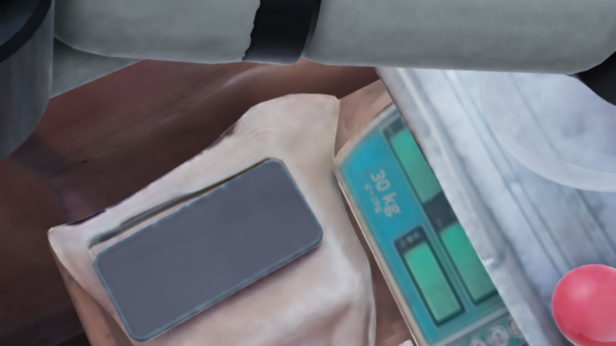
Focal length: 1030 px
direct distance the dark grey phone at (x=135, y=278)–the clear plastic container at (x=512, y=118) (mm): 290
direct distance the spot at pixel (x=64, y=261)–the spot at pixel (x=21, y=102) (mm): 471
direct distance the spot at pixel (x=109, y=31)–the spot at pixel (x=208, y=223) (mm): 411
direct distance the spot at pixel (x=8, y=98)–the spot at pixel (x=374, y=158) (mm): 467
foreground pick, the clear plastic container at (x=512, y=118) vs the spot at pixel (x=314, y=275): clear plastic container at (x=512, y=118)
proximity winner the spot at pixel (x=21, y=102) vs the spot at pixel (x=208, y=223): spot at pixel (x=21, y=102)
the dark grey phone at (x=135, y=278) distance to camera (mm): 735
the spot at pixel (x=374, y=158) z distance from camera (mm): 764
